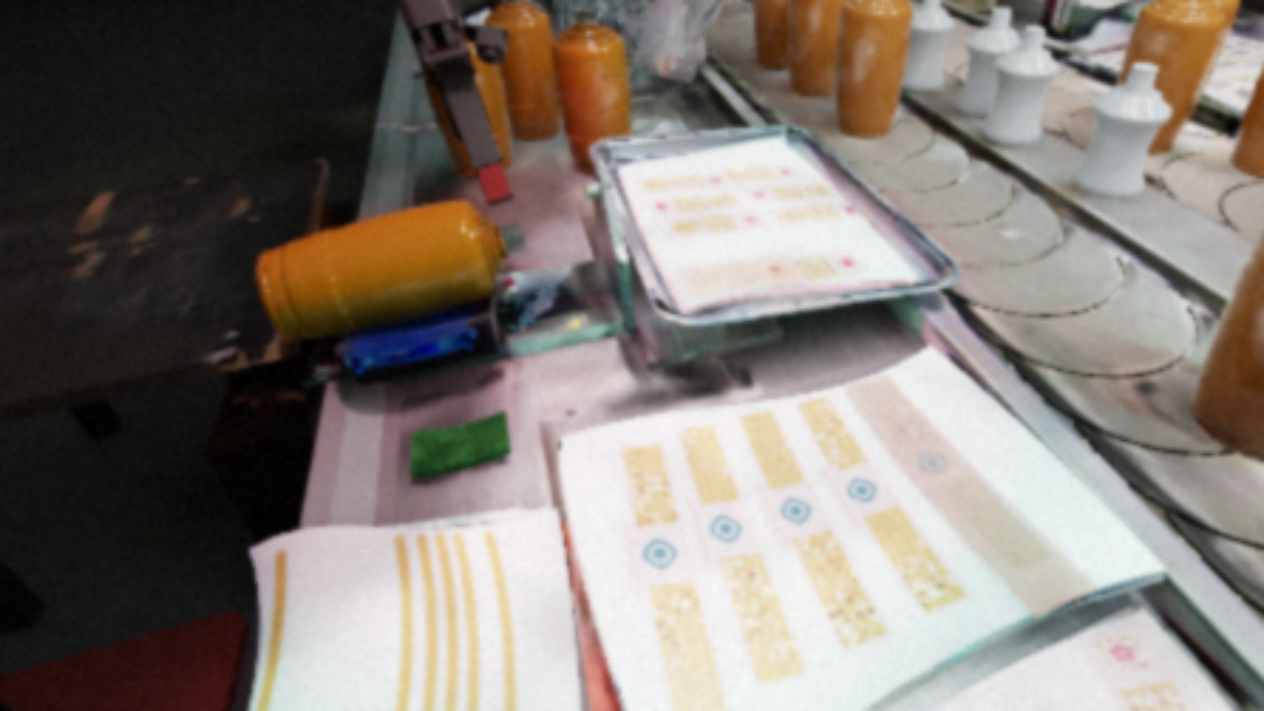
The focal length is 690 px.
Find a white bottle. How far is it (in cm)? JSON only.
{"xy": [1118, 131], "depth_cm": 69.1}
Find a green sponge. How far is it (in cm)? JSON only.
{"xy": [471, 443], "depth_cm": 49.8}
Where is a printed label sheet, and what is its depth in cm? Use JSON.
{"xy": [746, 616], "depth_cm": 38.0}
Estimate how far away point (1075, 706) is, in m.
0.35
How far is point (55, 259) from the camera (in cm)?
107.0
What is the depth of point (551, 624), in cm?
38.9
